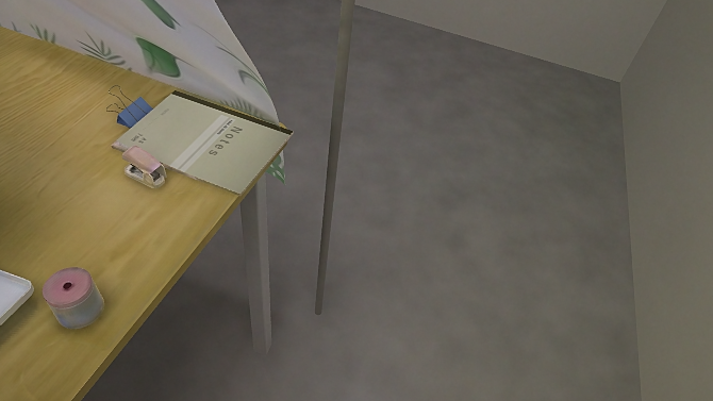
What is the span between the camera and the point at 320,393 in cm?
134.4

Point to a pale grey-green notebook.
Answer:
(198, 151)

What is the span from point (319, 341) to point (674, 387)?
3.006 feet

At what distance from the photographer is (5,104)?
2.787 ft

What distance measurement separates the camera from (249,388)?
1.34 meters

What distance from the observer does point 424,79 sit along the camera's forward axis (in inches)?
88.98

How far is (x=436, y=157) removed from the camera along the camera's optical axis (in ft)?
6.37

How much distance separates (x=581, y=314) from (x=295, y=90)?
4.447 ft

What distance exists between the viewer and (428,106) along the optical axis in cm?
213.6

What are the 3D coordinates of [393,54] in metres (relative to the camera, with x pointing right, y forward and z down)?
(0.175, 2.358, -0.681)

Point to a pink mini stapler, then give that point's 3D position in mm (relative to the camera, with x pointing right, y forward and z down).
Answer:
(142, 161), at (-294, 743, -56)

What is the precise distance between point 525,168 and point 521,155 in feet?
0.23

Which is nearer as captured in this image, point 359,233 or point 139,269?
point 139,269

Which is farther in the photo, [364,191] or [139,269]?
[364,191]

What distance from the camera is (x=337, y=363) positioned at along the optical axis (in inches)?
55.00

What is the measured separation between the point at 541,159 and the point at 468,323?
2.726ft

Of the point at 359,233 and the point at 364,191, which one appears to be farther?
the point at 364,191

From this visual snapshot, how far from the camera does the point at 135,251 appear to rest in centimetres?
70.1

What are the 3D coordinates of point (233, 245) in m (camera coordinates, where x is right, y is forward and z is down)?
(-0.364, 1.606, 0.131)
